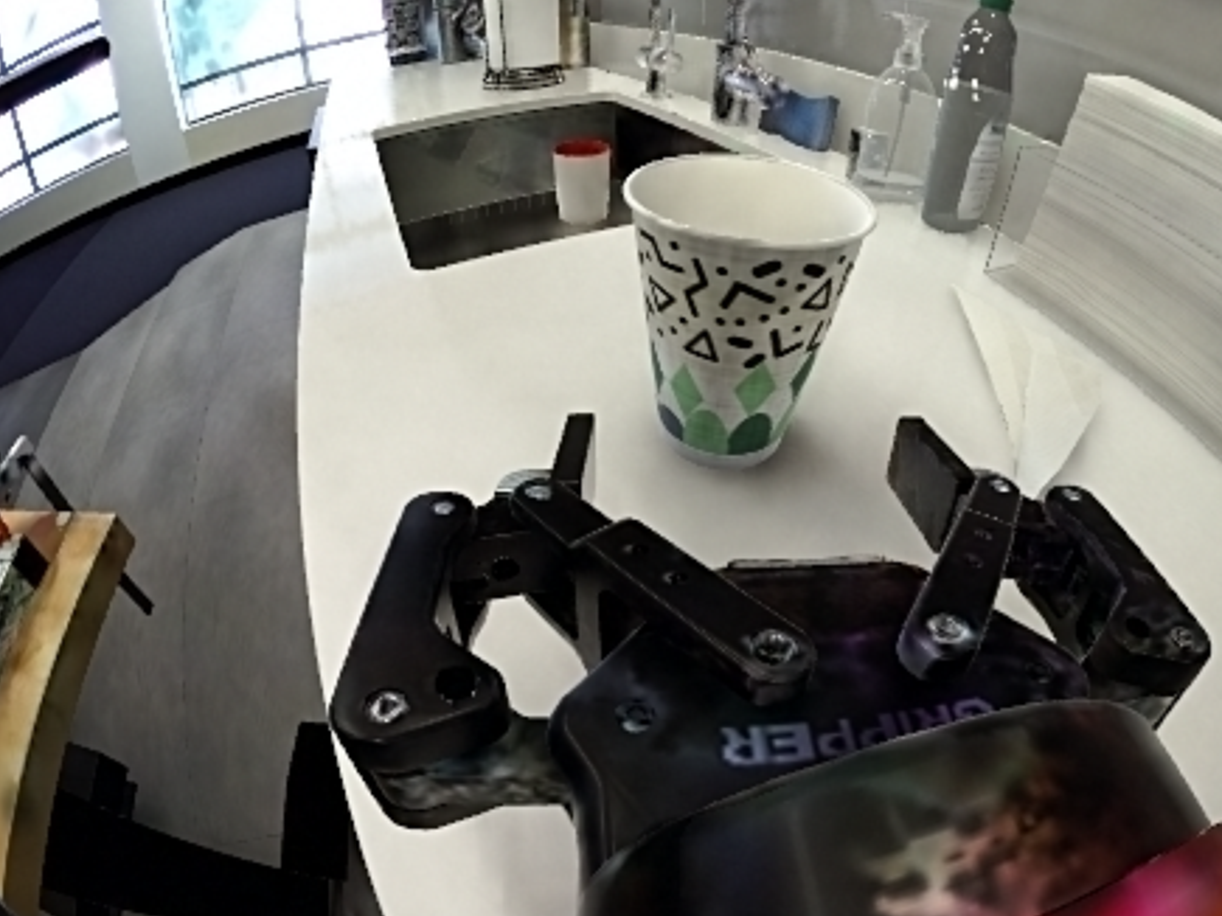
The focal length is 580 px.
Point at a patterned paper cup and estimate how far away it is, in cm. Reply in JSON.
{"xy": [712, 226], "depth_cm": 23.9}
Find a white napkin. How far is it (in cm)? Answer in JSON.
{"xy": [1040, 434], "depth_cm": 24.6}
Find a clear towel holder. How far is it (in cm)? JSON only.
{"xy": [1074, 237], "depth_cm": 30.5}
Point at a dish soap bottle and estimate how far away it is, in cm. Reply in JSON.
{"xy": [967, 113], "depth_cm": 37.4}
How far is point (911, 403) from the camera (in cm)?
27.5
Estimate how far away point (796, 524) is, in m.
0.22
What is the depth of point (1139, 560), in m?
0.08
